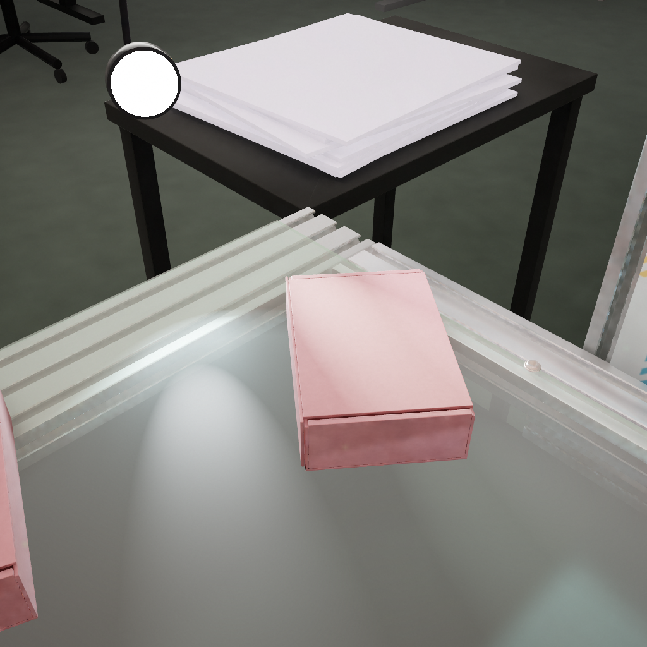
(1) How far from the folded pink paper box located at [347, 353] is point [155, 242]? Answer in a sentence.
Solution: A string stretched from point [155, 242] to the folded pink paper box located at [347, 353] would measure 67.2 centimeters.
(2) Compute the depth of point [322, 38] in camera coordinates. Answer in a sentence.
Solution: Seen from the camera, point [322, 38] lies at a depth of 100.0 centimeters.
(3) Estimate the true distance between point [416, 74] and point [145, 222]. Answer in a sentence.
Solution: The distance from point [416, 74] to point [145, 222] is 42.9 centimeters.
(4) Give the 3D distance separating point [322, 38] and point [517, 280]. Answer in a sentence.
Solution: Point [517, 280] lies at a distance from point [322, 38] of about 53.3 centimeters.
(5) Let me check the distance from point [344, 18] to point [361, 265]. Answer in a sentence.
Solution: The direct distance between point [344, 18] and point [361, 265] works out to 60.7 centimeters.
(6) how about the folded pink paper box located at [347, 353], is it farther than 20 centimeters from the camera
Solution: yes
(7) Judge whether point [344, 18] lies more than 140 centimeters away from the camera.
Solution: no
